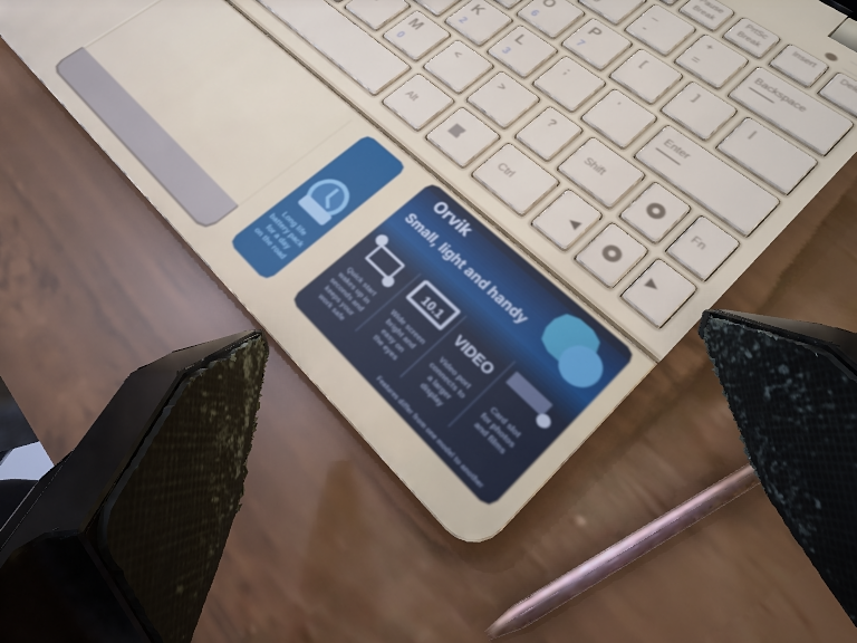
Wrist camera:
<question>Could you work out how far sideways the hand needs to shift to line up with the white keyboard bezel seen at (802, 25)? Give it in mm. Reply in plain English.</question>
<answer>It comes to 97 mm to the right.</answer>
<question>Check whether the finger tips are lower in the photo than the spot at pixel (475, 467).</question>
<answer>No.</answer>
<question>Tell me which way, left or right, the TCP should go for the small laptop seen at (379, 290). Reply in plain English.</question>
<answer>Looks like left.</answer>
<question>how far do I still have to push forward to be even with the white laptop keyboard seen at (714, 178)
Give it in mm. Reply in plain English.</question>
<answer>Around 48 mm to go.</answer>
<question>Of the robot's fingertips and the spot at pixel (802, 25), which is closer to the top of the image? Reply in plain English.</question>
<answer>The spot at pixel (802, 25) is nearer the top of the image than the robot's fingertips.</answer>
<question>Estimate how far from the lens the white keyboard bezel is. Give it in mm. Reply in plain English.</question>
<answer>154 mm or so.</answer>
